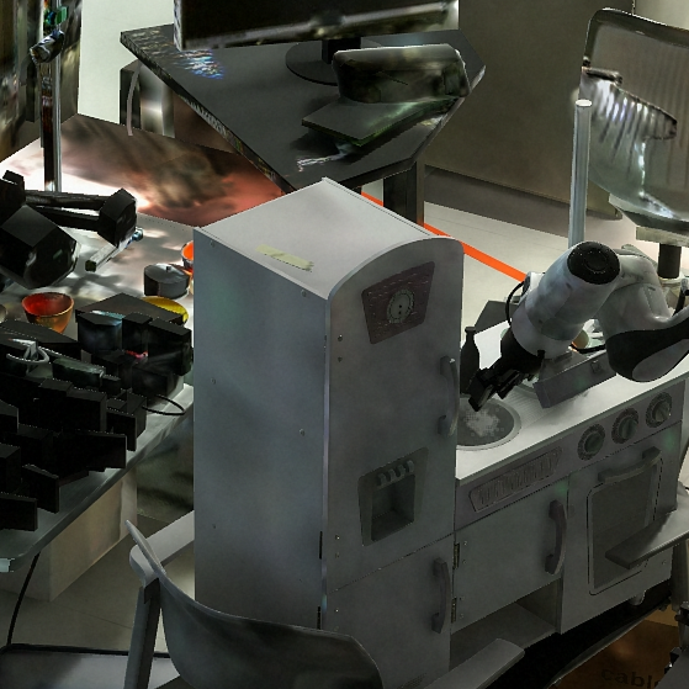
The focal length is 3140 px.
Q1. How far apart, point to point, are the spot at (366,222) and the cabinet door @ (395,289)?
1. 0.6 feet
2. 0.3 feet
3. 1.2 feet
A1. 1.

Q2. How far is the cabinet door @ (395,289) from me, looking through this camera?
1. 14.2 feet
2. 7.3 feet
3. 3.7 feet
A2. 1.

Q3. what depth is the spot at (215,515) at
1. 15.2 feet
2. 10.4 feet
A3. 1.

